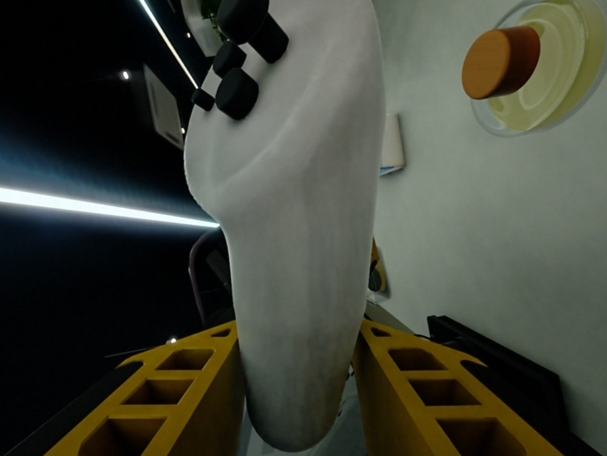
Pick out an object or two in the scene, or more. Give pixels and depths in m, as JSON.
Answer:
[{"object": "white hand controller", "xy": [283, 224], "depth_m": 0.051}]

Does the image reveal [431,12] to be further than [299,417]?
Yes

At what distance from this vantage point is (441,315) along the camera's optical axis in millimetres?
437

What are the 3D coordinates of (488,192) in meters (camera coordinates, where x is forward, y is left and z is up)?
(0.290, -0.212, 0.041)

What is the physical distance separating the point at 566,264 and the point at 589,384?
0.344ft

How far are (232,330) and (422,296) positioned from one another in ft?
1.621

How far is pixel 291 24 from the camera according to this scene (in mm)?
57

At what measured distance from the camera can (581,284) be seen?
0.696 ft

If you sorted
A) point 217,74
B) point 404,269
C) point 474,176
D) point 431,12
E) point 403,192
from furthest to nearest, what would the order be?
point 404,269, point 403,192, point 431,12, point 474,176, point 217,74

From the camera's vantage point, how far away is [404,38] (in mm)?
396

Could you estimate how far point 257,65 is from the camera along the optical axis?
62mm

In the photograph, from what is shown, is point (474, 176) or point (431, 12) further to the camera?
point (431, 12)

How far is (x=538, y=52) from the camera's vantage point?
187mm

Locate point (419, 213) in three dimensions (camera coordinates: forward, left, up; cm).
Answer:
(44.5, -20.6, 2.5)

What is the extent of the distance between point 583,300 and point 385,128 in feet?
1.153

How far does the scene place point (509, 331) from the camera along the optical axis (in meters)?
0.296

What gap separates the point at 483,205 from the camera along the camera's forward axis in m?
0.300

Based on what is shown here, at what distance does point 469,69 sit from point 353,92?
0.823 feet
